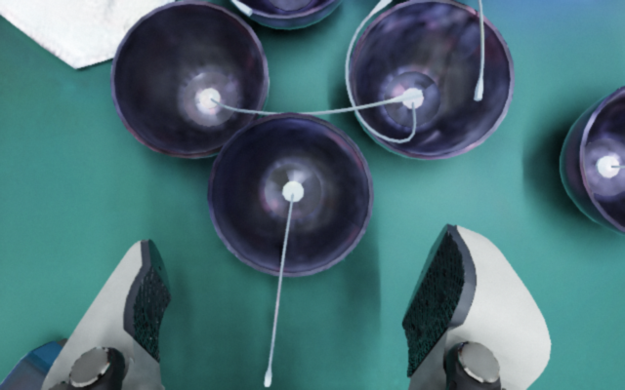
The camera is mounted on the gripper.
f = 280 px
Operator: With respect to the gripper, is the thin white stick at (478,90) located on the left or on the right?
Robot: Right
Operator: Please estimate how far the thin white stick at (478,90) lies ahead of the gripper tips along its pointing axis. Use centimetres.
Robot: 5.0 cm
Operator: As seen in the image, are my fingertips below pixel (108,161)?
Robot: Yes
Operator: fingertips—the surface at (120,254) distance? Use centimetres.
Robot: 12.1 cm
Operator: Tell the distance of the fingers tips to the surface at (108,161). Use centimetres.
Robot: 13.2 cm
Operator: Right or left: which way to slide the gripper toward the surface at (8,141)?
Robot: Left
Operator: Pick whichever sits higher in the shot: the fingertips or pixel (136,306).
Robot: The fingertips
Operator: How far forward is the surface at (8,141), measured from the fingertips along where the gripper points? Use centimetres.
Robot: 7.2 cm
